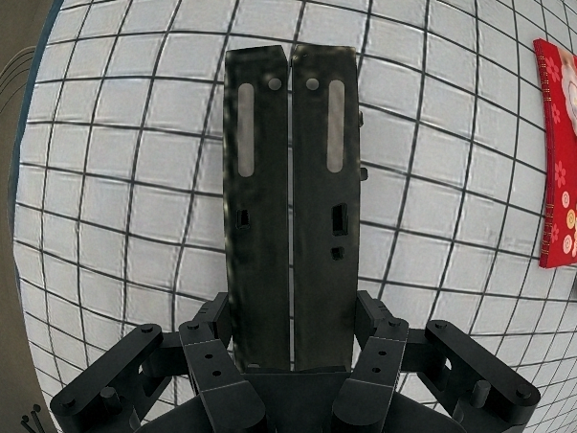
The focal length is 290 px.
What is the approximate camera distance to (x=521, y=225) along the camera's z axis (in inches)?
7.17

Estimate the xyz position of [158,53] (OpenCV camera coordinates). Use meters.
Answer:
(-0.094, -0.117, 0.169)

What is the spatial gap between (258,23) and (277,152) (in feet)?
0.369

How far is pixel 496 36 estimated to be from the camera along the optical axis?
16.4 centimetres

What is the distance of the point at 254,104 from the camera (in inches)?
4.90

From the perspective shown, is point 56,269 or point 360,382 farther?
point 56,269

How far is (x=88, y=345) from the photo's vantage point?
197 mm

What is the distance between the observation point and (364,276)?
187 millimetres

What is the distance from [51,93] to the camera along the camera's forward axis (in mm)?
171

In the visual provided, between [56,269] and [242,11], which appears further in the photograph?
[56,269]

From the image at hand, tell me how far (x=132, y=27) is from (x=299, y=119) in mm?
167

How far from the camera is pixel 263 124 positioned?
126 millimetres

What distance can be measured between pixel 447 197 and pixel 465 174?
0.076 ft

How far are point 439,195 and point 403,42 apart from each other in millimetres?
113

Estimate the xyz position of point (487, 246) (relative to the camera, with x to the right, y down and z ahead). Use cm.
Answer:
(15.3, 2.3, 18.4)

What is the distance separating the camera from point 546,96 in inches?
6.39

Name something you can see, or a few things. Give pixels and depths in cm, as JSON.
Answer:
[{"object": "black rectangular bracket", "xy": [330, 87], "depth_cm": 12.3}]

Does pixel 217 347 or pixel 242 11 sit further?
pixel 242 11
